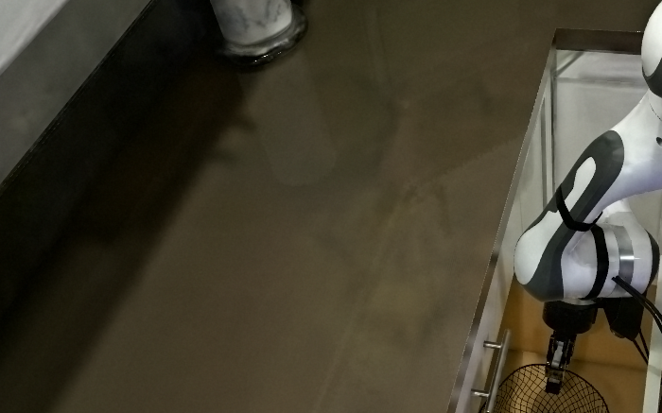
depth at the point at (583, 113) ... 1.4 metres
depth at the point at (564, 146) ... 1.5 metres
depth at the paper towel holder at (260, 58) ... 1.4 metres
